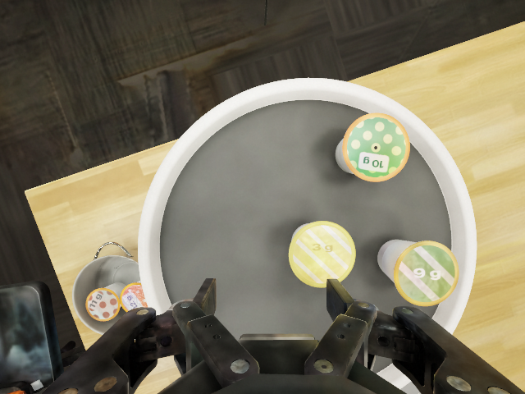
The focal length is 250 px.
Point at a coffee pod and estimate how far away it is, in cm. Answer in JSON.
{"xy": [332, 242], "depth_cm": 18.8}
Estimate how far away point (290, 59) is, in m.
1.136
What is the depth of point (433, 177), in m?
0.233
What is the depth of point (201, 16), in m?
1.117
